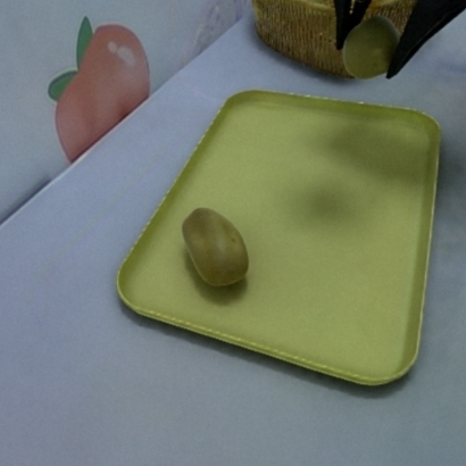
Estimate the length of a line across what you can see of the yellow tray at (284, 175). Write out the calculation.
Real size ~ 22.6 cm
Edges: (152, 216), (429, 251)
Size in the image = sqrt((429 - 152)**2 + (251 - 216)**2) = 279 px
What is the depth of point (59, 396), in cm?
31.8
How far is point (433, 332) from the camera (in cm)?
32.5
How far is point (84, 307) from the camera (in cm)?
36.6
